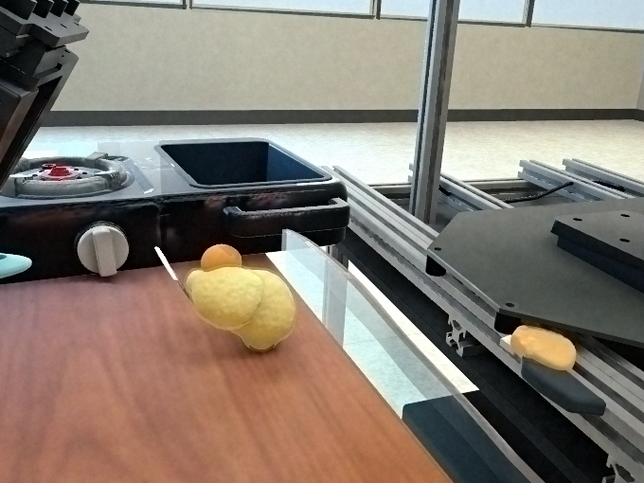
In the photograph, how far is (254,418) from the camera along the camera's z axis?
0.883ft

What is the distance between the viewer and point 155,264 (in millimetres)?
412

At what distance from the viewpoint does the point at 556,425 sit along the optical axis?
0.333 m

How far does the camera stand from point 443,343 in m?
0.415

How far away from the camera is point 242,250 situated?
1.433 feet

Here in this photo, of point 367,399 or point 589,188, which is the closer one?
point 367,399

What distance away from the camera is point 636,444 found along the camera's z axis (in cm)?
26.4

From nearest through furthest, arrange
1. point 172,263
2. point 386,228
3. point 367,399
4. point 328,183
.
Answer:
point 367,399
point 172,263
point 328,183
point 386,228

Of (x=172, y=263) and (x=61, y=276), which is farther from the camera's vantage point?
(x=172, y=263)

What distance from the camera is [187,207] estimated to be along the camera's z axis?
1.352ft

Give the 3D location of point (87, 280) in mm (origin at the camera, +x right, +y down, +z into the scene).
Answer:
(-136, 23, 389)

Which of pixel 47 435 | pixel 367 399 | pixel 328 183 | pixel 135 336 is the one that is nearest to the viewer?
pixel 47 435

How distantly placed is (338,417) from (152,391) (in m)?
0.081

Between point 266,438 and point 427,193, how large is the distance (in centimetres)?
41.5

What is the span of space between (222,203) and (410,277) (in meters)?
0.136

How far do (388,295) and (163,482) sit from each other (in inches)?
11.09

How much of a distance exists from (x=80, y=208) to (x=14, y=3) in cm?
21.7

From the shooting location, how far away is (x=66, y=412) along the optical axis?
0.268 metres

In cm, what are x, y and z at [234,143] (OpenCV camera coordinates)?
(-7.4, -8.3, 56.5)

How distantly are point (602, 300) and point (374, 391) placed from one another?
14.2cm

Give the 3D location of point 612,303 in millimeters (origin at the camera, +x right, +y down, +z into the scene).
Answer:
(153, 33, 344)

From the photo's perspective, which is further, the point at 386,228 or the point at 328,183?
the point at 386,228

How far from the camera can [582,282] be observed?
0.368m
